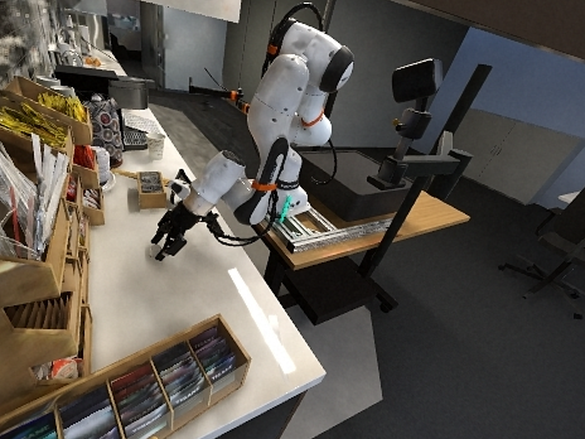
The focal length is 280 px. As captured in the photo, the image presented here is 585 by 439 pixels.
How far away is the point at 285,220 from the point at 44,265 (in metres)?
0.915

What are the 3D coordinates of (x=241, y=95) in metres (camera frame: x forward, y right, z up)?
(1.239, -0.244, 0.570)

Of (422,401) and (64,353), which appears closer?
(64,353)

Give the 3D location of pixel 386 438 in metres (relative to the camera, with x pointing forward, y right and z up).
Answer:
(1.369, 0.425, -1.029)

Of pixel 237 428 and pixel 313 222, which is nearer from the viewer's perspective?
pixel 237 428

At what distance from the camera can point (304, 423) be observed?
1.303 meters

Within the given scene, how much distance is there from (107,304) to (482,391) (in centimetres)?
205.8

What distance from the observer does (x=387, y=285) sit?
2.328 meters

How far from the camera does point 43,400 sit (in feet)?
1.117

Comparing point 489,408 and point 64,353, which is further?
point 489,408

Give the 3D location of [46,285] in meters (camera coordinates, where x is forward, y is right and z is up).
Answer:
(0.287, -0.292, -0.078)

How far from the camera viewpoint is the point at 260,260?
2154 millimetres

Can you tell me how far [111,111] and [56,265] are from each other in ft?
3.109

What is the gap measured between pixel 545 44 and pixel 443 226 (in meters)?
1.346

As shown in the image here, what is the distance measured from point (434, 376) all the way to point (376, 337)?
352mm

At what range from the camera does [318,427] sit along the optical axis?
4.296ft

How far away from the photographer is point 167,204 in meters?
0.966

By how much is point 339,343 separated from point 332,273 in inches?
17.00

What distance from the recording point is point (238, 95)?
1.236 m

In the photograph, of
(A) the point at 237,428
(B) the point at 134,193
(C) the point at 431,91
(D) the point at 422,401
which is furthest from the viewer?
(D) the point at 422,401

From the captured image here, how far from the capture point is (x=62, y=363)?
410 mm

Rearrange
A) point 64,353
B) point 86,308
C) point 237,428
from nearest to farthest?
1. point 64,353
2. point 86,308
3. point 237,428

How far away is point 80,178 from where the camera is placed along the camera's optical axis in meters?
0.672
